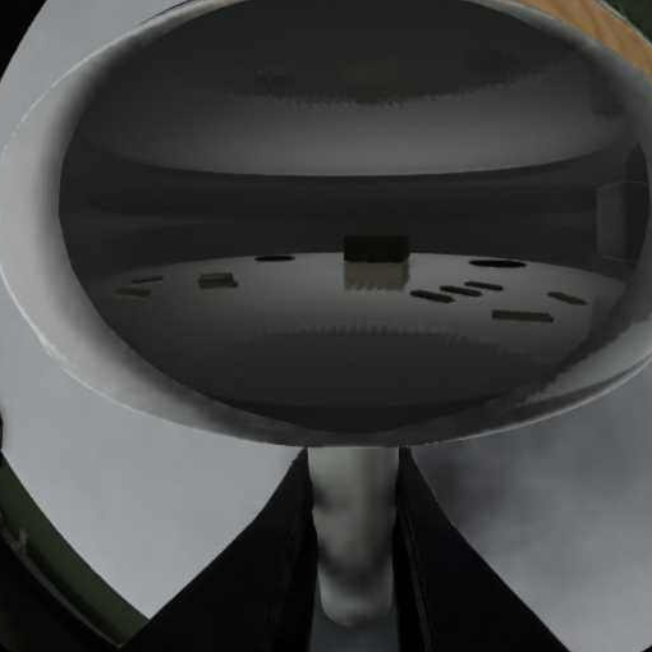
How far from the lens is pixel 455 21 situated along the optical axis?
0.019 meters

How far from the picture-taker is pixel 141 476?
7.54 inches

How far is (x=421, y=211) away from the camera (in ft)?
0.388

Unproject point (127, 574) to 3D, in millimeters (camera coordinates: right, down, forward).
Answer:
(-181, 233, 240)

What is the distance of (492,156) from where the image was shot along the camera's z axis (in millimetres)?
71

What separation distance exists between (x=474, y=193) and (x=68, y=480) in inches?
13.29

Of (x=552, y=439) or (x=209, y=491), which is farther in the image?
(x=209, y=491)

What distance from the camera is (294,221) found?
0.124 meters

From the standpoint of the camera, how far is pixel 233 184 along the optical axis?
10.6 cm

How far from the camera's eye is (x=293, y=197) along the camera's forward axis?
0.392 feet

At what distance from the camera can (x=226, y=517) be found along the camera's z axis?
178 millimetres

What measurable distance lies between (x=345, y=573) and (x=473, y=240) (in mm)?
108

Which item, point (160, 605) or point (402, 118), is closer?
point (402, 118)

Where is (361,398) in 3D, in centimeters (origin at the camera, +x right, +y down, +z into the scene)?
(0.2, 0.4, 2.1)

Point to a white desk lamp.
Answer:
[423, 161]

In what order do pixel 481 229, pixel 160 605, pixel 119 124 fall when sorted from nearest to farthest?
1. pixel 119 124
2. pixel 481 229
3. pixel 160 605

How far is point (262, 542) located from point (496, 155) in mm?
95

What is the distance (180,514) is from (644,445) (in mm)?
250
